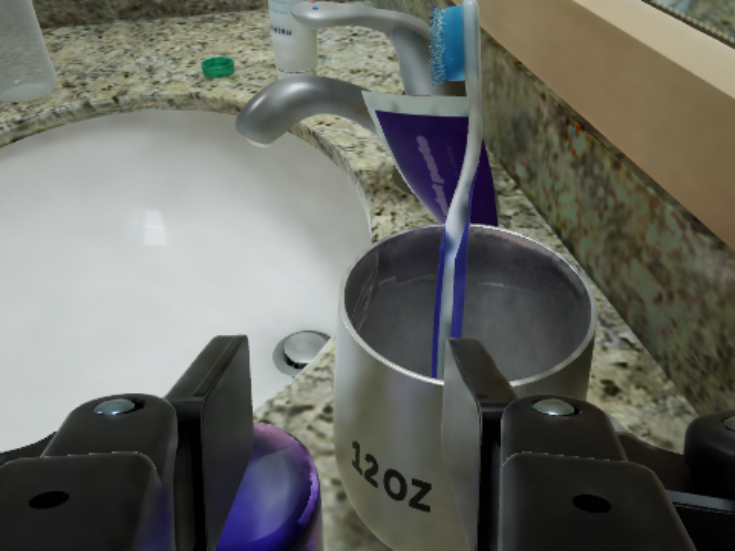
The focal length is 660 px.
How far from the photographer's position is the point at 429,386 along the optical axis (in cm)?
17.5

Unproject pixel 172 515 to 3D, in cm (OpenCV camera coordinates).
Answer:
(-1.9, 2.4, 6.5)

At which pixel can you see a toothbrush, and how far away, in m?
(457, 54), 0.211 m

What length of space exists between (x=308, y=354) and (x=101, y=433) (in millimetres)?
481

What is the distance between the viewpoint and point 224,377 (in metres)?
0.095

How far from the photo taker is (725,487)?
0.211 feet

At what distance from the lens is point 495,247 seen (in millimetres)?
234

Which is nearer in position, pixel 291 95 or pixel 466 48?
pixel 466 48

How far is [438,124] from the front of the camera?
10.78 inches

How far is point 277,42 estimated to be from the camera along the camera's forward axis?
57.3cm

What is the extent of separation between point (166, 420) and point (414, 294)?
185 millimetres

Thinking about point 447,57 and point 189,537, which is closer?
point 189,537

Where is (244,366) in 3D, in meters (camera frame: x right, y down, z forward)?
(-0.021, 0.015, 0.112)

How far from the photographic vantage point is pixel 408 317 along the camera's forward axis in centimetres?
25.7

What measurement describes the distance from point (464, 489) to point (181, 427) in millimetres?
40

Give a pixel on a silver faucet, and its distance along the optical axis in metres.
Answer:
(291, 92), 0.407 metres

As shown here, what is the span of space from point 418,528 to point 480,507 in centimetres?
13.7

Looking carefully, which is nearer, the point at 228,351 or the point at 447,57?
the point at 228,351

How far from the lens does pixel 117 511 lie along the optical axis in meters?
0.043
